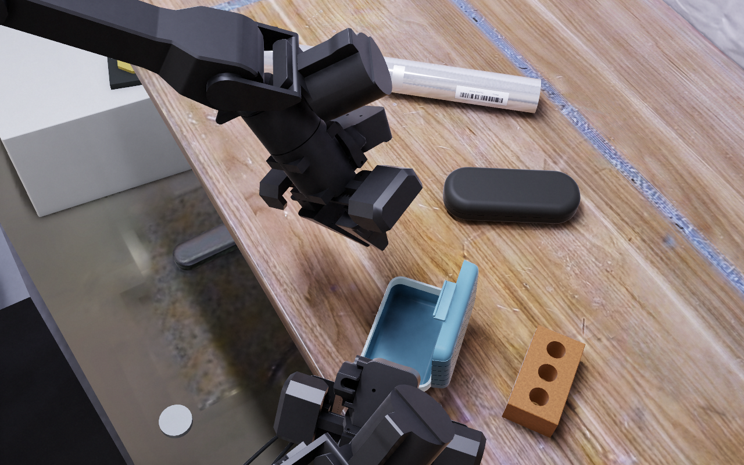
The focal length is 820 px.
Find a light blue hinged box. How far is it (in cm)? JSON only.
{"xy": [401, 325], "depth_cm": 89.1}
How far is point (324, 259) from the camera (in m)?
0.94
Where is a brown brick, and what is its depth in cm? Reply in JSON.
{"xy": [542, 382], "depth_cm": 82.5}
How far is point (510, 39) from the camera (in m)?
1.16
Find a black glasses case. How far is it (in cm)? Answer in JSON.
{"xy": [512, 198], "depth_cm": 95.8}
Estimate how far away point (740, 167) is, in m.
1.05
